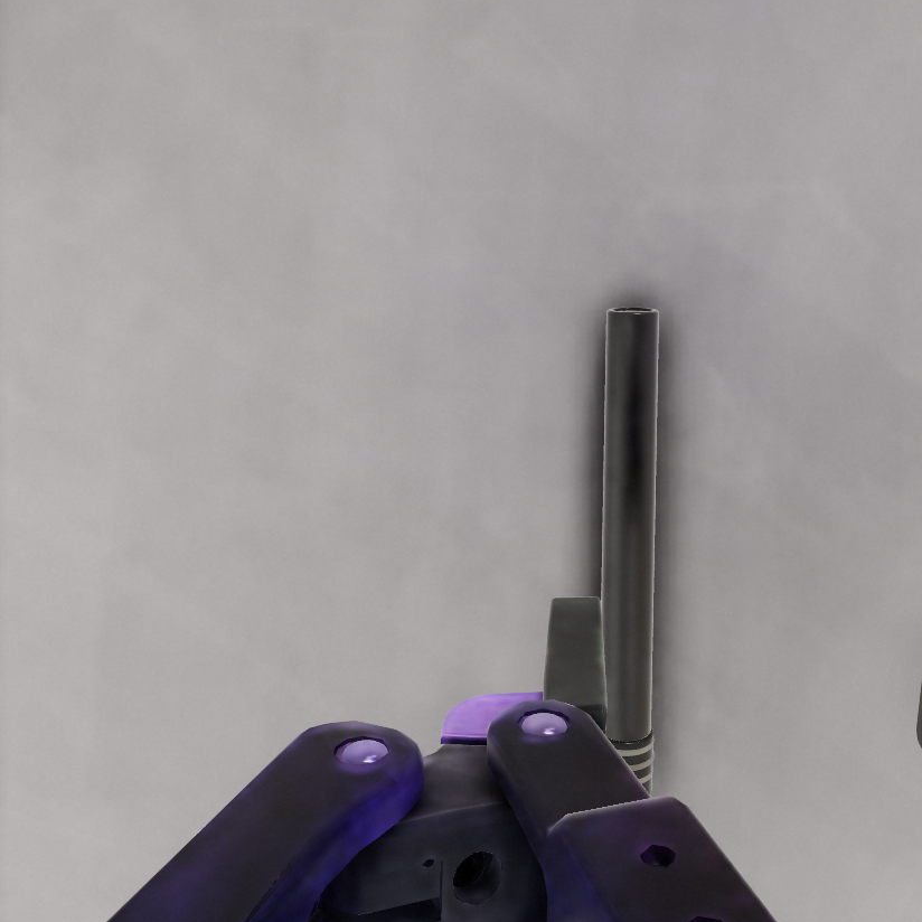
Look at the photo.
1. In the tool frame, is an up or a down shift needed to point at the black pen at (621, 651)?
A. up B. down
B. down
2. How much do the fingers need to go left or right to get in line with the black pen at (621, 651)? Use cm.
Left by 1.8 cm
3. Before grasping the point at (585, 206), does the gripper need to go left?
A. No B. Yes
B. Yes
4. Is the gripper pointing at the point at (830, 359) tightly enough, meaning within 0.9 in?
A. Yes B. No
B. No
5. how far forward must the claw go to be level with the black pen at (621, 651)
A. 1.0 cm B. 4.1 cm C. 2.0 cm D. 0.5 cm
B. 4.1 cm
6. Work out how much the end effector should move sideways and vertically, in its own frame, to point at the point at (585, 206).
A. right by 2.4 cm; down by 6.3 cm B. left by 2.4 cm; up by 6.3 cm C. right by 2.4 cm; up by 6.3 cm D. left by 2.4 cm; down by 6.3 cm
B. left by 2.4 cm; up by 6.3 cm
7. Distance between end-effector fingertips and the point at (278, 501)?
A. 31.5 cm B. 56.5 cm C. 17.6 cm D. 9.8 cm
D. 9.8 cm
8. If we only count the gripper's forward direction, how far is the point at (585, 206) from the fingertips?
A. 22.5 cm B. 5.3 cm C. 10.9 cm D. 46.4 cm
B. 5.3 cm
